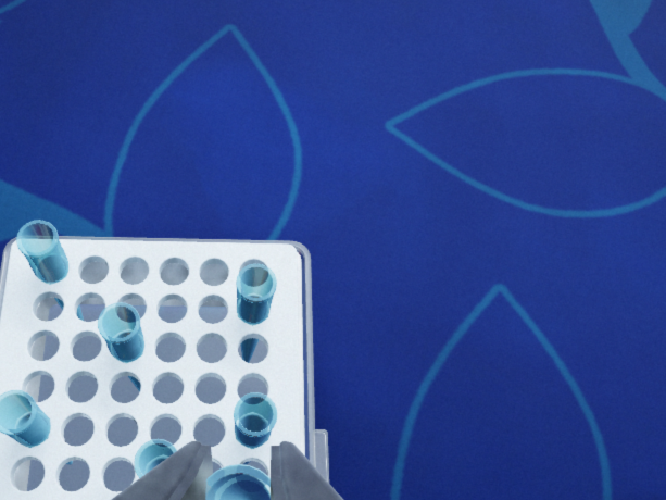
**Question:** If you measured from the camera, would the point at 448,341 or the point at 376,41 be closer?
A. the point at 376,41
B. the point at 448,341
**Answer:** B.

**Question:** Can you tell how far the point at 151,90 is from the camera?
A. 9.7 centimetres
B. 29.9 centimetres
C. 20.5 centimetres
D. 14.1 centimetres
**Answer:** B.

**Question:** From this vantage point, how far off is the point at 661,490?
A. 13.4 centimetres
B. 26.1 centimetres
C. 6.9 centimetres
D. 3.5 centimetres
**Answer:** B.

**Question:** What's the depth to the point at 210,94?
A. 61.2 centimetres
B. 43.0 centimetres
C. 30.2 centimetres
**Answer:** C.

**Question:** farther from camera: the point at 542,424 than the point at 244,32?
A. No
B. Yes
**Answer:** A.

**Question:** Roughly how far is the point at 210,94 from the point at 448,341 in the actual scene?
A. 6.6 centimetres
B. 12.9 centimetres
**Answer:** B.

